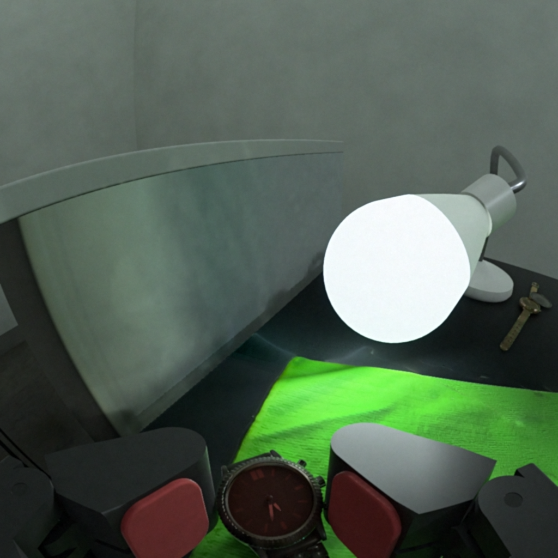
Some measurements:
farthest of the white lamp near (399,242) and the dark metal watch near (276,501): the white lamp
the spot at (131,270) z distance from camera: 0.183 m
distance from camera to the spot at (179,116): 1.218 m
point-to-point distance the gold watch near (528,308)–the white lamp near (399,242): 0.282 m
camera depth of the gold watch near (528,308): 0.249 m
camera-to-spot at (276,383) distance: 0.194 m
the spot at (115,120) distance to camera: 1.299 m
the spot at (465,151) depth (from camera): 0.674 m
